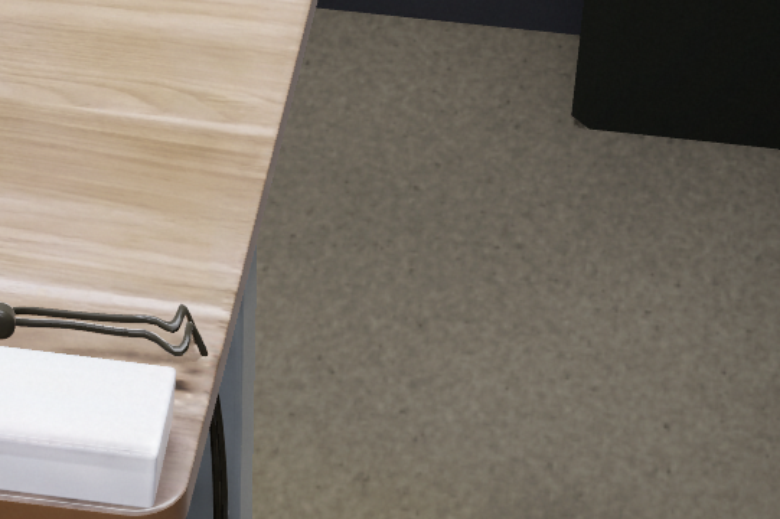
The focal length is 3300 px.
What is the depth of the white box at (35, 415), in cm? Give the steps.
Physical span ≈ 8.0 cm
Opposite edges: (26, 492), (44, 351)
Apparent span = √((44 - 26)² + (492 - 351)²) = 142 px
Distance = focal length × physical span / apparent span = 3300 × 8.0 / 142 = 185.9 cm
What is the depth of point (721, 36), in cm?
334.4
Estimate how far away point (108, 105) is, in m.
2.05
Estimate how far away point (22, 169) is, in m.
2.00
